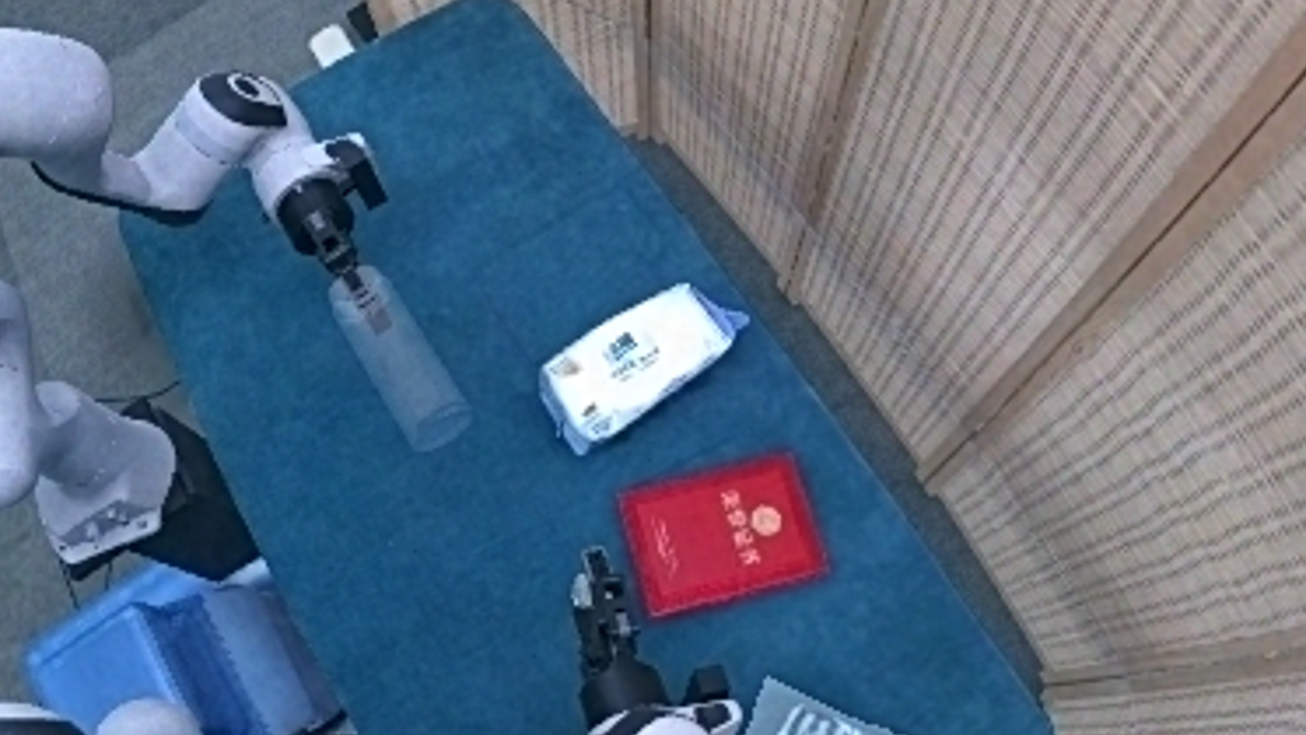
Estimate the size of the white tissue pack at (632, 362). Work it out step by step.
True size ≈ 23.6 cm
Endpoints: (553, 416), (717, 306)
Apparent size = √((717 - 553)² + (416 - 306)²) = 197 px
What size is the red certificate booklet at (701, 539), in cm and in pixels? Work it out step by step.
True size ≈ 22.0 cm
Endpoints: (634, 556), (811, 512)
Apparent size = √((811 - 634)² + (556 - 512)²) = 182 px
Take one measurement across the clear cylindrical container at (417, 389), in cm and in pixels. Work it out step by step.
True size ≈ 15.5 cm
Endpoints: (367, 304), (448, 440)
Apparent size = √((448 - 367)² + (440 - 304)²) = 158 px
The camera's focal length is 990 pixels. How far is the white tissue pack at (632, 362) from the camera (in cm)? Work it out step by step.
Depth = focal length × true size / apparent size = 990 × 23.6 / 197 = 118.6 cm
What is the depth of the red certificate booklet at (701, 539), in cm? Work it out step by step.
Depth = focal length × true size / apparent size = 990 × 22.0 / 182 = 119.7 cm
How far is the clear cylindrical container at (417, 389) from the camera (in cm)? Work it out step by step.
Depth = focal length × true size / apparent size = 990 × 15.5 / 158 = 97.1 cm
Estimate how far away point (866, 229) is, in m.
1.575
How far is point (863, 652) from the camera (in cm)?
114.2
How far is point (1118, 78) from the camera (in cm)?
87.5
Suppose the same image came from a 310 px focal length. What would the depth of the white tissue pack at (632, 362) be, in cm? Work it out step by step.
Depth = focal length × true size / apparent size = 310 × 23.6 / 197 = 37.1 cm
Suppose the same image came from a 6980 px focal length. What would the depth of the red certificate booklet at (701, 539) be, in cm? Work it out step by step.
Depth = focal length × true size / apparent size = 6980 × 22.0 / 182 = 843.7 cm
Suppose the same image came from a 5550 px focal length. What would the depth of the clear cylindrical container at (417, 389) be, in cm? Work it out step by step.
Depth = focal length × true size / apparent size = 5550 × 15.5 / 158 = 544.5 cm
